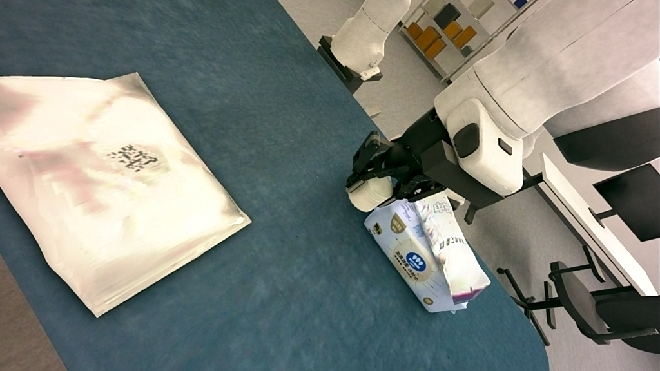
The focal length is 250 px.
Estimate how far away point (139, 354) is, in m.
0.24
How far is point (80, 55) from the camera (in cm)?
35.2
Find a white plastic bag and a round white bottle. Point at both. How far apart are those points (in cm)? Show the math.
White plastic bag: at (117, 157), depth: about 27.9 cm
Round white bottle: at (364, 205), depth: about 37.8 cm
Gap in the image plane: about 29.4 cm
Depth gap = 37.8 - 27.9 = 9.9 cm
Distance = sqrt(gap in the image plane^2 + depth gap^2) = sqrt(29.4^2 + 9.9^2) = 31.0 cm
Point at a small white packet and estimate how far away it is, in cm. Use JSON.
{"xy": [467, 283], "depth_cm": 41.7}
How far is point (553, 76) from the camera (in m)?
0.20
